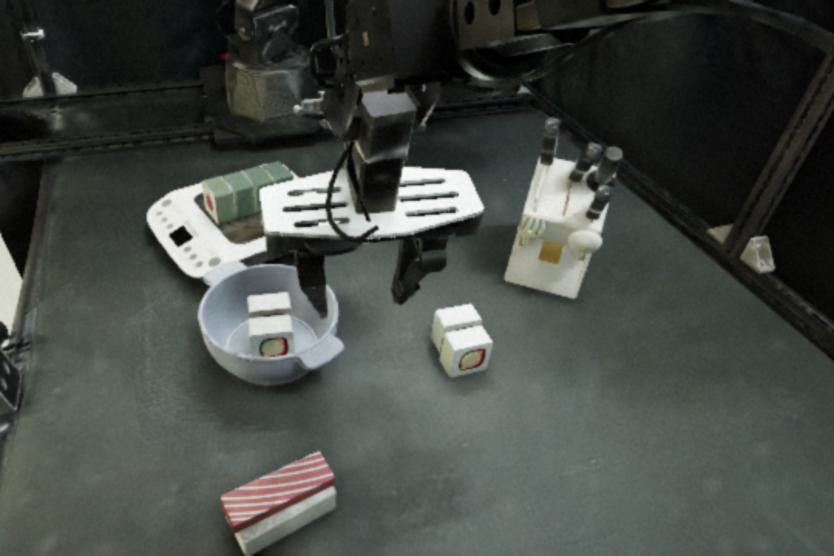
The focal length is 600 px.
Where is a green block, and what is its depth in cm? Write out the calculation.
Location: (218, 210)
Opposite edges: (213, 177), (225, 222)
Size in pixels = √((225 − 213)² + (222 − 177)²) = 47 px
Actual size ≈ 4.8 cm
Distance = focal length × actual size / size in pixels = 600 × 4.8 / 47 = 61.3 cm
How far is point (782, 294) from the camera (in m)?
0.609
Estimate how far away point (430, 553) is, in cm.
41.3
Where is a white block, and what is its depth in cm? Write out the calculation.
Location: (457, 320)
Opposite edges: (431, 336), (473, 308)
Size in pixels = √((473 − 431)² + (336 − 308)²) = 50 px
Actual size ≈ 4.8 cm
Distance = focal length × actual size / size in pixels = 600 × 4.8 / 50 = 57.6 cm
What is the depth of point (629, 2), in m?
0.144
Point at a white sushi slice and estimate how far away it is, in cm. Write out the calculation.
Location: (457, 351)
Opposite edges: (440, 357), (492, 345)
Size in pixels = √((492 − 440)² + (357 − 345)²) = 53 px
Actual size ≈ 4.7 cm
Distance = focal length × actual size / size in pixels = 600 × 4.7 / 53 = 53.2 cm
